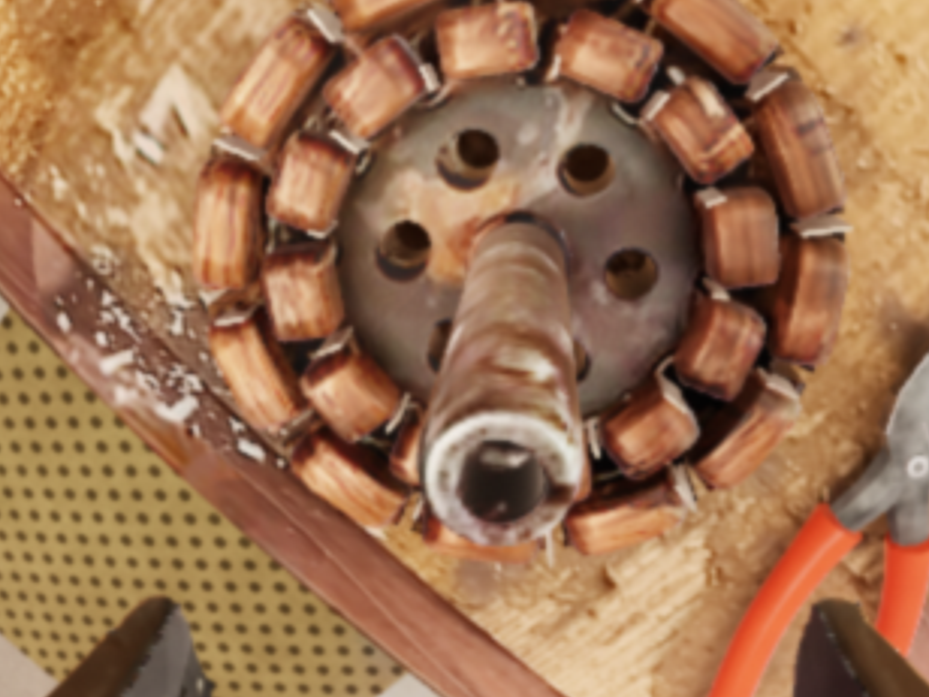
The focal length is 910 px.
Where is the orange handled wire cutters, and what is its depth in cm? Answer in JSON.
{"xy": [921, 390], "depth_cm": 21.4}
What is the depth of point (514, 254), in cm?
14.1
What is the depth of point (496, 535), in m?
0.088
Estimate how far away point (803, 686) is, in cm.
9.3
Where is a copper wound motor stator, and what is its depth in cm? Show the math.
Location: (357, 342)
Opposite edges: (248, 422), (786, 63)
Apparent size = sqrt((786 - 248)^2 + (422 - 63)^2) = 647 px
Actual size ≈ 12.6 cm
Distance = focal length * actual size / apparent size = 910 * 12.6 / 647 = 17.7 cm
